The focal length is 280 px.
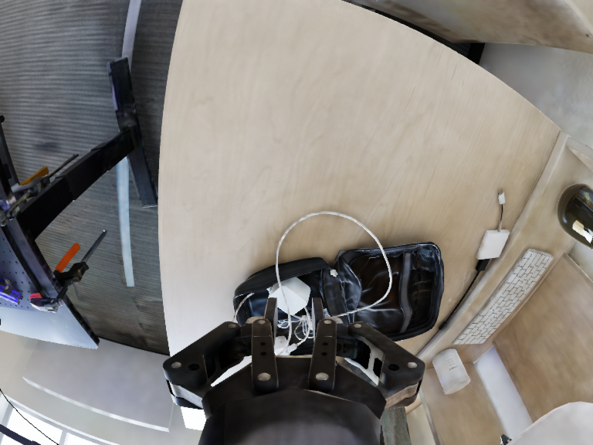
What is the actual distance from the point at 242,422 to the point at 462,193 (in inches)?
15.26

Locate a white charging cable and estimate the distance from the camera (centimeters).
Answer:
[292,347], 44.7 centimeters

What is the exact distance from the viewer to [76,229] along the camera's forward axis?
1.158 meters

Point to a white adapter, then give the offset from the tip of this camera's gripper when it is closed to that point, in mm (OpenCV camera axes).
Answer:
(494, 237), offset (328, -44, 170)

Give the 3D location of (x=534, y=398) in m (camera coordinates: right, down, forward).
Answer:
(0.548, 0.404, 0.390)

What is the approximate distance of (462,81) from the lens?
0.265 meters

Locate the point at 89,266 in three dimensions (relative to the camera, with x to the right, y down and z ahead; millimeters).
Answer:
(-1173, 248, 1288)

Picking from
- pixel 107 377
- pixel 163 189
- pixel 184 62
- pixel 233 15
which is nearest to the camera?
pixel 233 15

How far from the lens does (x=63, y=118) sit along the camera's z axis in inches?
34.01

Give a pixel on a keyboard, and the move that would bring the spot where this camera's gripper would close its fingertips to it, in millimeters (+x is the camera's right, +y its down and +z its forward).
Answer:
(503, 307), offset (447, 114, 260)

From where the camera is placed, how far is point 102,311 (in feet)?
4.901

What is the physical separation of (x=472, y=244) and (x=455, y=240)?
0.141 ft

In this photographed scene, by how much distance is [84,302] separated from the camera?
1444 millimetres

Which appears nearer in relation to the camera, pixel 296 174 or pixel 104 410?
pixel 296 174

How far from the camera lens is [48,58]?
708 millimetres

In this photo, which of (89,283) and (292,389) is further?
(89,283)

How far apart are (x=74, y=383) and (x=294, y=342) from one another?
176.9cm

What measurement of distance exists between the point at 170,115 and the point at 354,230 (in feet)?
0.875

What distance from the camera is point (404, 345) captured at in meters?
0.544

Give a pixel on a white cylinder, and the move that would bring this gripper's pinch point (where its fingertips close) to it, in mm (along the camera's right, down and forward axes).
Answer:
(452,369), offset (347, 259, 285)

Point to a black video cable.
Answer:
[479,268]

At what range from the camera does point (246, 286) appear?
0.365 metres
